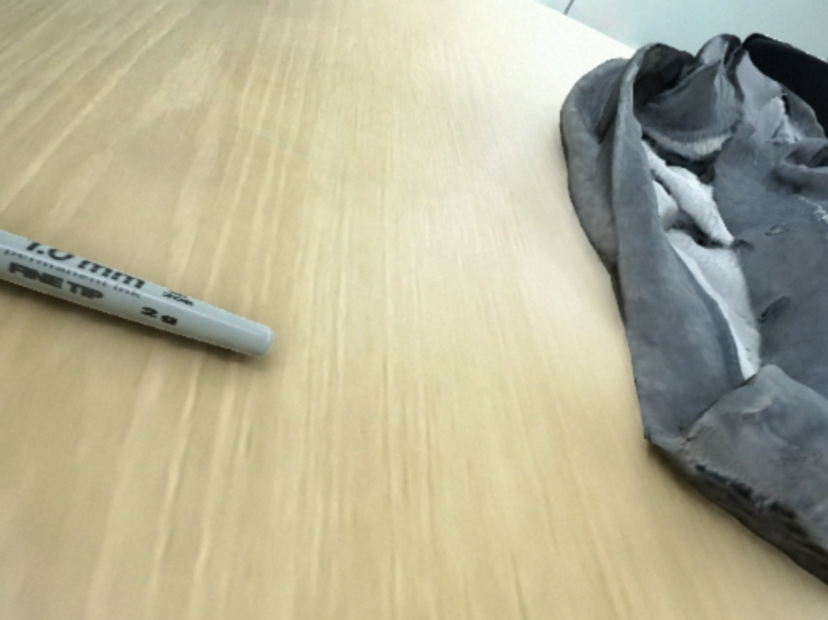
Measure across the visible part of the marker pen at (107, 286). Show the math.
Actual size: about 1.1 cm
Edge pixels: (99, 310), (113, 269)
Size in pixels = sqrt((113 - 99)^2 + (310 - 269)^2) = 43 px
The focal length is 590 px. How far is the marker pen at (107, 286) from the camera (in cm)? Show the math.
Depth = focal length * actual size / size in pixels = 590 * 1.1 / 43 = 15.1 cm
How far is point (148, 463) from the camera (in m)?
0.13
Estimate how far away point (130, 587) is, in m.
0.12
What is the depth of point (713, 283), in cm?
30.5
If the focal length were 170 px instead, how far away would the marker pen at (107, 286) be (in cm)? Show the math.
Depth = focal length * actual size / size in pixels = 170 * 1.1 / 43 = 4.3 cm
